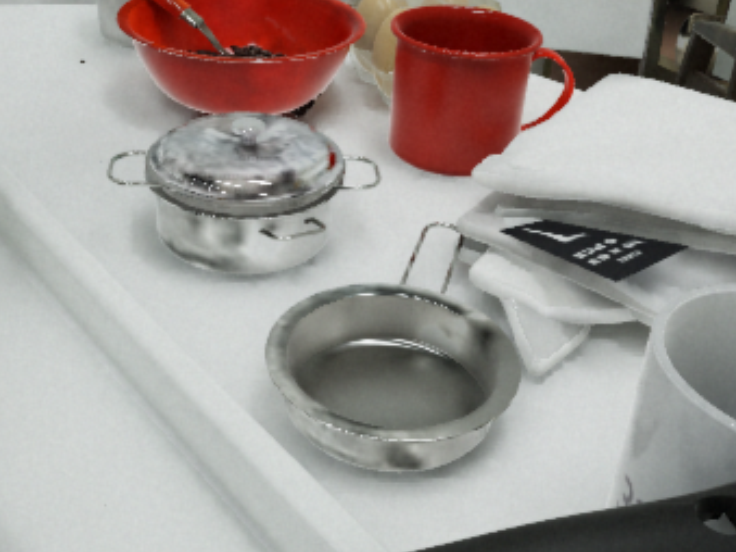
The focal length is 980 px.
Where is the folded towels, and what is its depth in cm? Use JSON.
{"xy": [624, 129], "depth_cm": 49.9}
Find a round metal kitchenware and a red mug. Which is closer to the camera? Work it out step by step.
Round metal kitchenware: pixel (283, 148), depth ~ 48.4 cm
Red mug: pixel (465, 85), depth ~ 55.6 cm
Compare the depths: 48.4 < 55.6
Answer: round metal kitchenware
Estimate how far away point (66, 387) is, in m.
0.393
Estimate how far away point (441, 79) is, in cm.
55.7
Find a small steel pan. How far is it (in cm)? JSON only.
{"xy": [365, 398], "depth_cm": 40.2}
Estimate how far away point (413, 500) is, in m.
0.355
